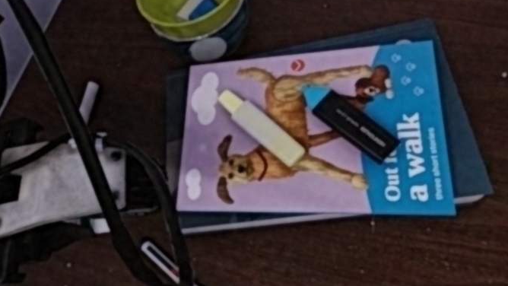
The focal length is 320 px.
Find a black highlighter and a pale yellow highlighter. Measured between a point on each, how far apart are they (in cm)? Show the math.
Black highlighter: at (349, 126), depth ≈ 26.8 cm
Pale yellow highlighter: at (267, 131), depth ≈ 28.5 cm
Offset in the image plane ≈ 6.7 cm
Depth offset = 28.5 - 26.8 = 1.7 cm
Total distance = √(offset in the image plane² + depth offset²) = √(6.7² + 1.7²) = 6.9 cm
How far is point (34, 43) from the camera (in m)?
0.086
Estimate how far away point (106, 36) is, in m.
0.451
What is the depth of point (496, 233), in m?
0.272
